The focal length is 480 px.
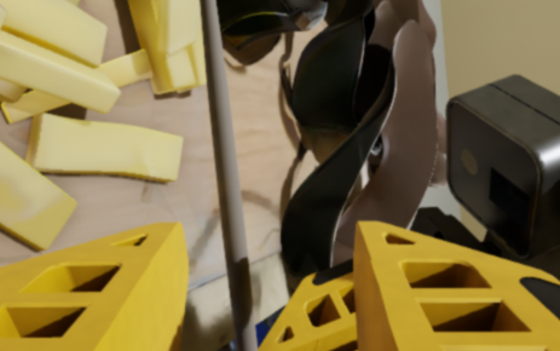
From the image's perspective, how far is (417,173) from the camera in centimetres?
45.5

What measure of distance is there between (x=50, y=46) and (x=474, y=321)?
23.6cm

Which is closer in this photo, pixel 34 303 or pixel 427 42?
pixel 34 303

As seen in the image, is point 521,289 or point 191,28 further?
point 191,28

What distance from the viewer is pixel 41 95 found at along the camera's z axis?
0.801 ft

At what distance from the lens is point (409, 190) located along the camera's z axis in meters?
0.458

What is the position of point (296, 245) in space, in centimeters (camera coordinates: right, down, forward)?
(1.4, 5.8, 40.1)

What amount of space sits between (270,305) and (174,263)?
1.078 ft

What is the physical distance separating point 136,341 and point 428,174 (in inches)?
16.62

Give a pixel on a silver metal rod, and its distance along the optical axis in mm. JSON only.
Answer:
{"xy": [225, 128], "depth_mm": 91}

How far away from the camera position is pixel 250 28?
0.331m

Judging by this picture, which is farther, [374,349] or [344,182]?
[344,182]

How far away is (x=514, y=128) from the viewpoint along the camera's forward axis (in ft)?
0.405

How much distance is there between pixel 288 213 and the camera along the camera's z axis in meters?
0.400

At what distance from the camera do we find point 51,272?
7.3 centimetres

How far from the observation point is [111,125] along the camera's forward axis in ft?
0.885

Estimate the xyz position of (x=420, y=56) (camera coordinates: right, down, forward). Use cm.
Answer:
(12.6, -10.7, 42.5)
